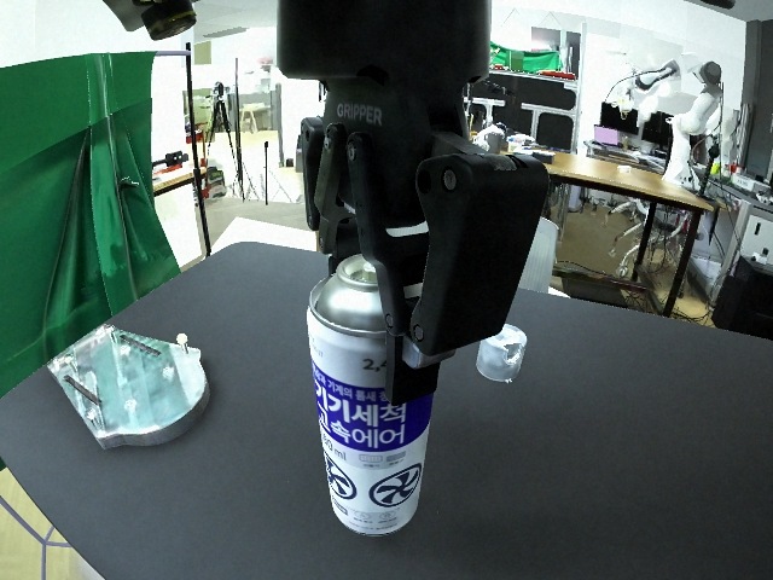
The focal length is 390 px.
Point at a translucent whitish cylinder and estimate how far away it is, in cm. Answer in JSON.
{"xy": [499, 357], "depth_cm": 45.9}
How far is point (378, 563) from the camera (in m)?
0.269
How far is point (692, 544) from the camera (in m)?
0.242
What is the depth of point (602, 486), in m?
0.324
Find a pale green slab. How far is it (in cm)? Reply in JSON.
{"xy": [102, 363], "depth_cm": 43.4}
